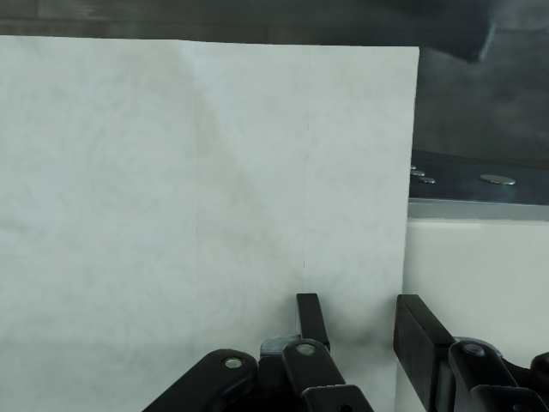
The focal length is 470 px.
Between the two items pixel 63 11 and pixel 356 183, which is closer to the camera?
pixel 356 183

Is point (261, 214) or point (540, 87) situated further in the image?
point (540, 87)

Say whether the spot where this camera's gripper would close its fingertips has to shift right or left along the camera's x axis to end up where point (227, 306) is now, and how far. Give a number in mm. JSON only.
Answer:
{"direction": "left", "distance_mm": 45}

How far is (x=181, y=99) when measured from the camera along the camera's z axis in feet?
0.511

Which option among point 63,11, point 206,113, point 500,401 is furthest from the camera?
point 63,11

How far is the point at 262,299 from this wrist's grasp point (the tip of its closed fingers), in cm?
3.3

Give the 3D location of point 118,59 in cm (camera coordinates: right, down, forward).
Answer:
(-5.1, -4.8, 15.5)

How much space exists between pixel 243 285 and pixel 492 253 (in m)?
0.091

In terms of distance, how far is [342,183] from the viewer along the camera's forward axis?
0.520ft

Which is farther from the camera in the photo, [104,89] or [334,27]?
[334,27]

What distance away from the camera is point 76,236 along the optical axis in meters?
0.165

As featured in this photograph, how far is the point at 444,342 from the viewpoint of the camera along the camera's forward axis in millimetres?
129

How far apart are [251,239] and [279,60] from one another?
6.1 cm

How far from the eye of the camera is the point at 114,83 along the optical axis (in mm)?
157

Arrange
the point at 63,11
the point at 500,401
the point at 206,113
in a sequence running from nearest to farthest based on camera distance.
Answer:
1. the point at 500,401
2. the point at 206,113
3. the point at 63,11

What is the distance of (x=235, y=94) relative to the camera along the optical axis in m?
0.155

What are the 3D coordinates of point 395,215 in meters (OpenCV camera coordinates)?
(0.041, 0.003, 0.160)

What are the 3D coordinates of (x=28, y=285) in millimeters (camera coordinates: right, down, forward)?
(-88, 28, 167)

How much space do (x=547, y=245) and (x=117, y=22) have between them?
0.990 meters

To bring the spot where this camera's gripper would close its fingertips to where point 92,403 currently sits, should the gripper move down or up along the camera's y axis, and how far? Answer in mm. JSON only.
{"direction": "down", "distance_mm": 34}

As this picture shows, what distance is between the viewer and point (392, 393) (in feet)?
0.555

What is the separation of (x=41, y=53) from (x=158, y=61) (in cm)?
3.9

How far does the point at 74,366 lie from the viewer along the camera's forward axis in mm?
172

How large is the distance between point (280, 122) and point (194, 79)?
0.031 m

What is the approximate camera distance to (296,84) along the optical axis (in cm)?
15.4

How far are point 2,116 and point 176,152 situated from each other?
0.060 m

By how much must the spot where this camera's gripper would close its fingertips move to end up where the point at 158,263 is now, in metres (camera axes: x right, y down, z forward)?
(-0.069, -0.020, 0.001)
